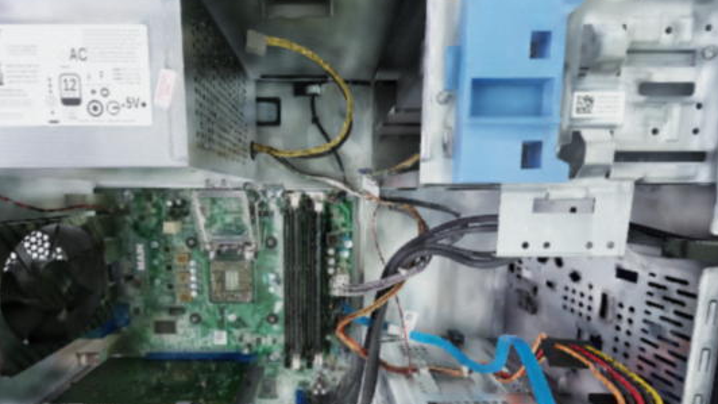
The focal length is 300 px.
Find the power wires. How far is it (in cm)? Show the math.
Pixel: (393, 280)
Endpoints: (343, 292), (428, 264)
Apparent size = √((428 − 343)² + (292 − 264)²) = 89 px
Real size ≈ 7.5 cm
Distance = focal length × real size ÷ apparent size = 300 × 7.5 ÷ 89 = 25.3 cm
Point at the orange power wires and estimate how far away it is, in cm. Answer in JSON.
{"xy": [390, 293], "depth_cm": 24.1}
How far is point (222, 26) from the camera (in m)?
0.190
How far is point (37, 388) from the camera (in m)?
0.231
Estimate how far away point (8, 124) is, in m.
0.137
